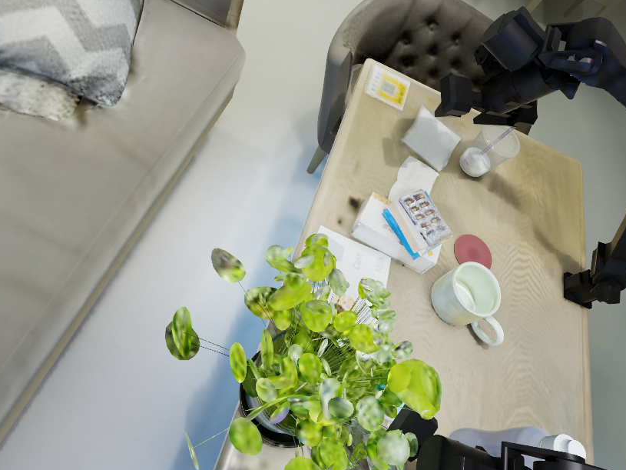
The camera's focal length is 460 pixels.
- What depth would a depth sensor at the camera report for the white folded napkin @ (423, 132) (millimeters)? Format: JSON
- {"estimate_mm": 1050}
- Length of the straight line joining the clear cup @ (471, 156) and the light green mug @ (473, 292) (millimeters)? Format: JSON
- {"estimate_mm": 304}
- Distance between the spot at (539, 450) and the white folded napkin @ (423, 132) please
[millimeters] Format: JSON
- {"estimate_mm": 736}
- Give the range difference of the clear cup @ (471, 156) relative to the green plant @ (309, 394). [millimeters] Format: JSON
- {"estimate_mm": 459}
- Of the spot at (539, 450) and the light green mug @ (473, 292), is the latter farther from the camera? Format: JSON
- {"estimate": true}
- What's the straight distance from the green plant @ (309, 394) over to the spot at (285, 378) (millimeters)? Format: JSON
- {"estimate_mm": 83}
